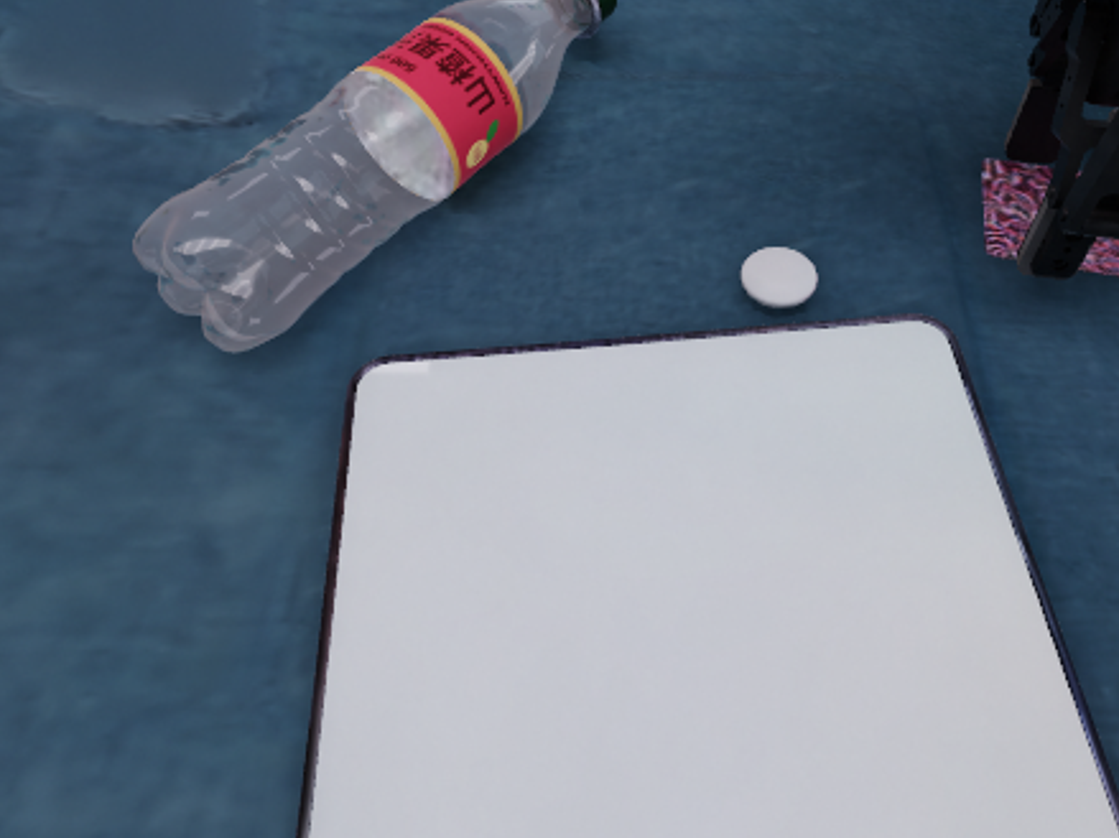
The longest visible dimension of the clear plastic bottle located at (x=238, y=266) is twenty-three centimetres.
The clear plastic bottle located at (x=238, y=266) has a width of six centimetres.
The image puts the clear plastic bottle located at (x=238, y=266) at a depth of thirty-two centimetres.
